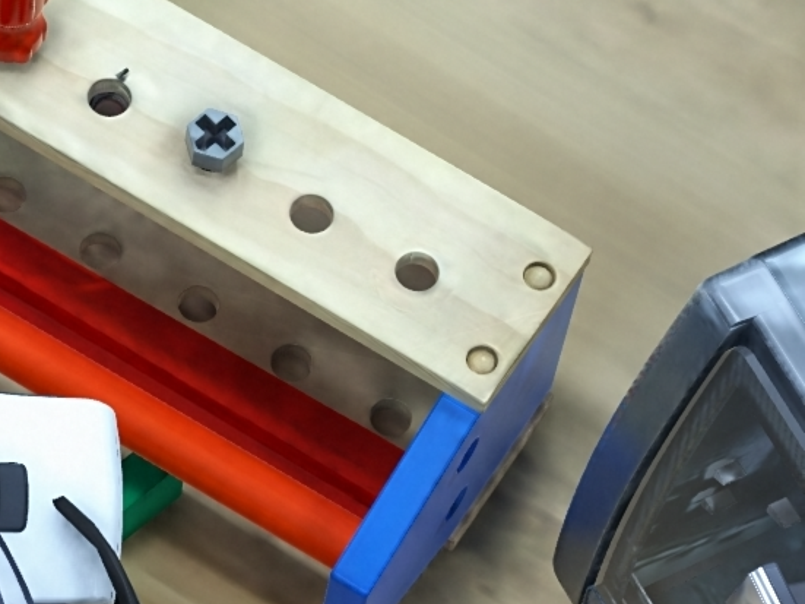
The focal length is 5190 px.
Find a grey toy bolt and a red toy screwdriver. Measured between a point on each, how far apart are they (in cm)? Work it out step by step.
Grey toy bolt: pixel (205, 135), depth ≈ 173.8 cm
Red toy screwdriver: pixel (19, 22), depth ≈ 172.4 cm
Gap in the image plane ≈ 7.2 cm
Depth gap = 173.8 - 172.4 = 1.4 cm
Total distance = √(gap in the image plane² + depth gap²) = √(7.2² + 1.4²) = 7.3 cm
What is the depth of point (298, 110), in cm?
175.0
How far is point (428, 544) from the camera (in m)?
1.768
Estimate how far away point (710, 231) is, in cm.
187.1
